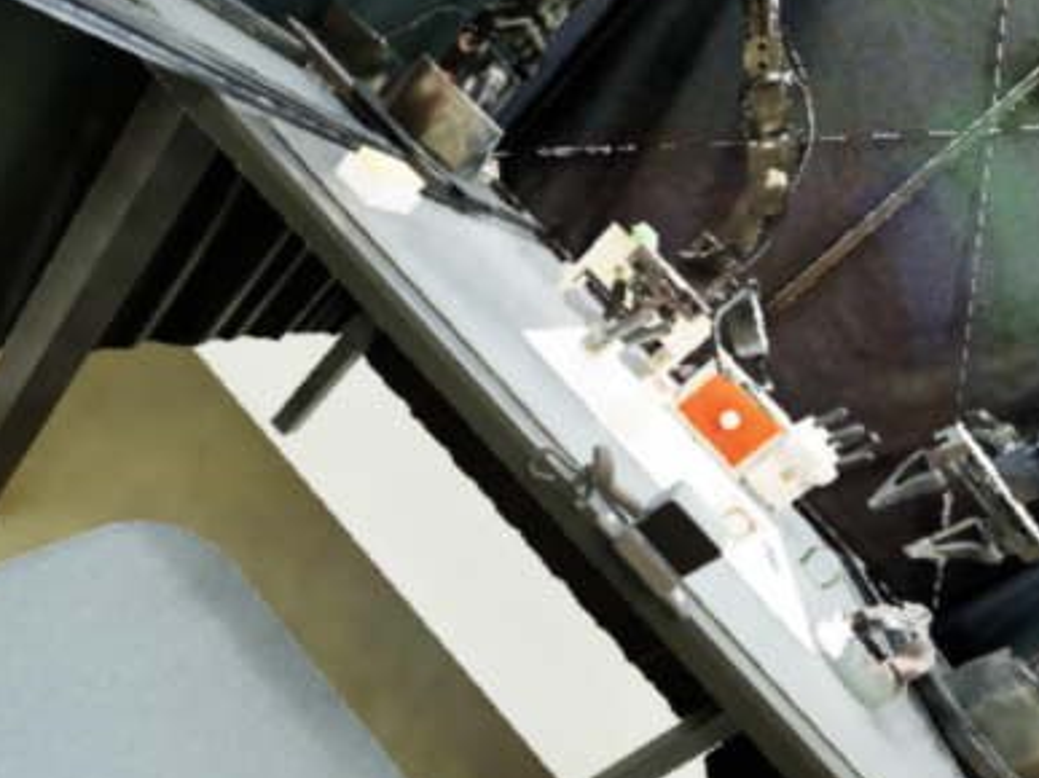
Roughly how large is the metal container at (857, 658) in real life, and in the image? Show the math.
True span ~ 7.8 cm
Opposite edges: (837, 676), (913, 619)
Span in pixels = sqrt((913 - 837)**2 + (676 - 619)**2) = 95 px
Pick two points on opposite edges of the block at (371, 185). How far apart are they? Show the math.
True span ~ 7.1 cm
Opposite edges: (341, 166), (410, 210)
Span in pixels = sqrt((410 - 341)**2 + (210 - 166)**2) = 82 px
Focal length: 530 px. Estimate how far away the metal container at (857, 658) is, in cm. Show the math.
Distance = focal length * true span / span in pixels = 530 * 7.8 / 95 = 43.5 cm
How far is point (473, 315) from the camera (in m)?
0.42
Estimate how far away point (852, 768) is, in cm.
32.6
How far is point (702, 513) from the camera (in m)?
0.30
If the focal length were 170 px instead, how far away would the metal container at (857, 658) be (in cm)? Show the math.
Distance = focal length * true span / span in pixels = 170 * 7.8 / 95 = 14.0 cm
